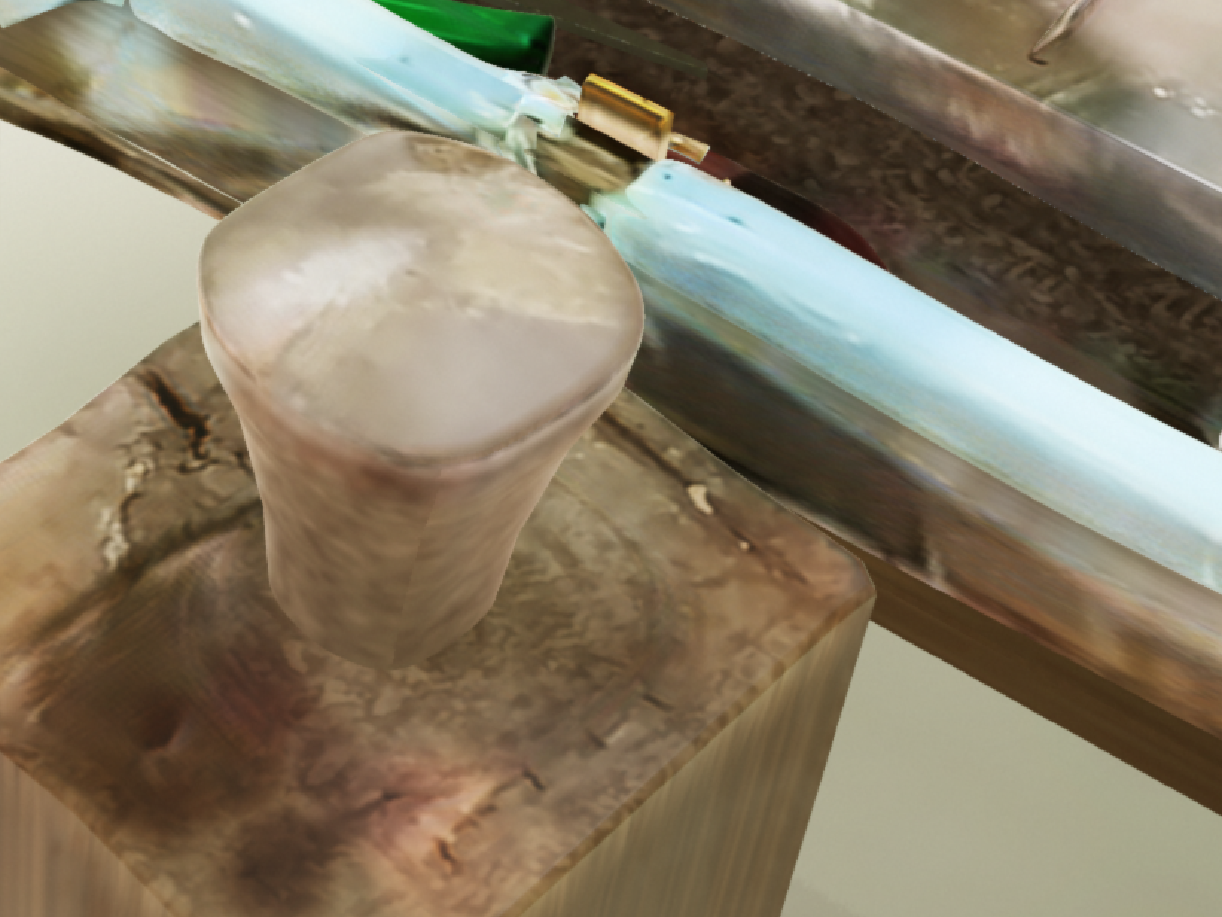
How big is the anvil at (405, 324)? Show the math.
Physical size ≈ 9.0 cm
Opposite edges: (267, 556), (506, 157)
Size in the image = √((506 - 267)² + (556 - 157)²) = 465 px
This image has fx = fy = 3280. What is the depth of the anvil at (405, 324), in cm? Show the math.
Distance = focal length × physical size / size in the image = 3280 × 9.0 / 465 = 63.5 cm
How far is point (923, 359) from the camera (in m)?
0.673
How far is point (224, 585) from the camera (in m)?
0.644
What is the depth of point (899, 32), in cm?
70.3
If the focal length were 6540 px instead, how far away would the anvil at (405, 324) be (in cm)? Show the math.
Distance = focal length × physical size / size in the image = 6540 × 9.0 / 465 = 126.6 cm
